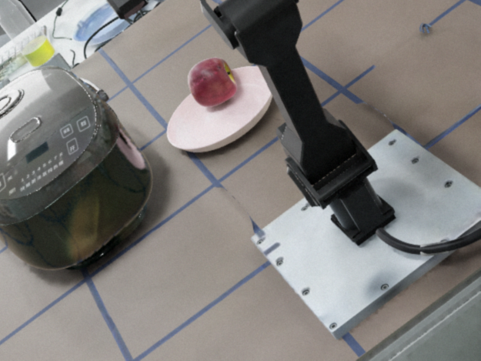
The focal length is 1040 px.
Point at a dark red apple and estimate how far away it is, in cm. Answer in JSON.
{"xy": [209, 77], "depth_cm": 169.3}
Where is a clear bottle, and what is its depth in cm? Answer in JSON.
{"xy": [9, 20], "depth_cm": 246.1}
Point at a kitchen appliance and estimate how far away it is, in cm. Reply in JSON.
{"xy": [20, 172], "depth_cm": 150.3}
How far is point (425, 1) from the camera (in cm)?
165.7
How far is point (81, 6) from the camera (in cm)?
269.0
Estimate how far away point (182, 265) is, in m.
1.477
